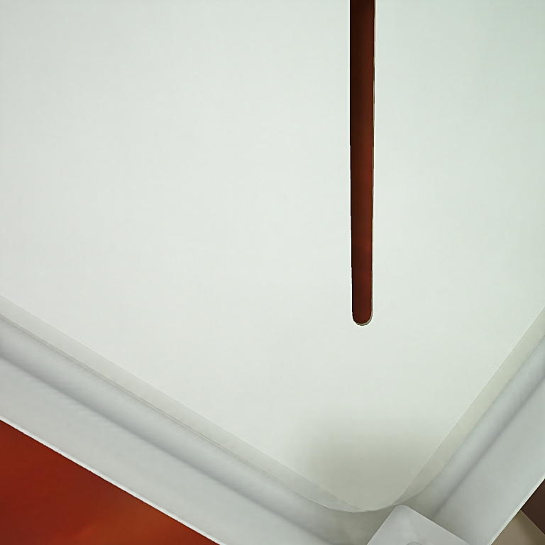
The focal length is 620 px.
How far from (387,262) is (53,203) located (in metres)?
0.069

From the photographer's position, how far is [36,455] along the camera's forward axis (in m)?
0.223

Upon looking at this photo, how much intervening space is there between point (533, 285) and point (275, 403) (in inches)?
2.33

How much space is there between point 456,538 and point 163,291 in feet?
0.281

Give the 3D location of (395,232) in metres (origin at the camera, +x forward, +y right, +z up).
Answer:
(0.126, 0.025, 0.008)

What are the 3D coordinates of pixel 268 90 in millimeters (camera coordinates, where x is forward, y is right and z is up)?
(122, -1, 35)

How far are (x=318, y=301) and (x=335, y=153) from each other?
0.031m

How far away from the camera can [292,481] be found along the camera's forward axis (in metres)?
0.139

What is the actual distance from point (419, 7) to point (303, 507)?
12.5 cm

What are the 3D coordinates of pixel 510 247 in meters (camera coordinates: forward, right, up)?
(0.127, 0.049, 0.005)

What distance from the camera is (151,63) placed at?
0.393 feet

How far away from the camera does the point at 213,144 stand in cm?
12.3

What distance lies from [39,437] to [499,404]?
113mm

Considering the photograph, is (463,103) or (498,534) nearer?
(463,103)

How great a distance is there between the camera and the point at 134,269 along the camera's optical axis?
12.9 centimetres

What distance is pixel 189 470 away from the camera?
0.530ft

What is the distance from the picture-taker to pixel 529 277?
129 mm

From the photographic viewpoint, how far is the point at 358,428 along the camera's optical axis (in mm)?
135

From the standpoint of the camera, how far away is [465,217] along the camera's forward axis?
12.6 cm

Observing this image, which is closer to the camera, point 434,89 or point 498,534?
point 434,89
